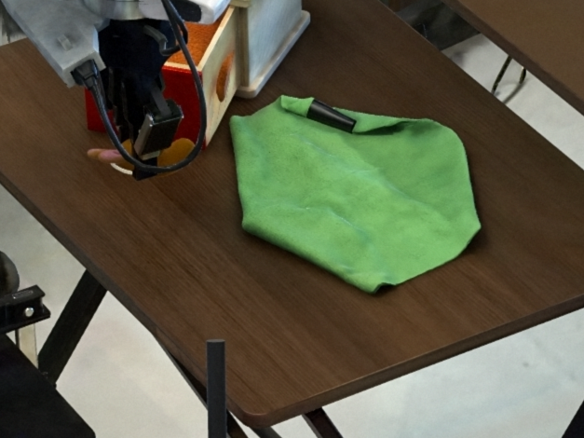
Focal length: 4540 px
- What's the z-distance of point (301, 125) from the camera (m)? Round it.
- approximately 4.2 metres
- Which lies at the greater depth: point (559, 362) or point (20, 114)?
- point (559, 362)
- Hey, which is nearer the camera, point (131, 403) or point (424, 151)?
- point (424, 151)
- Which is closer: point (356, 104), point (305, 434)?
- point (356, 104)
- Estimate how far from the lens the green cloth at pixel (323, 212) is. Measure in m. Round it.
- approximately 4.1 metres
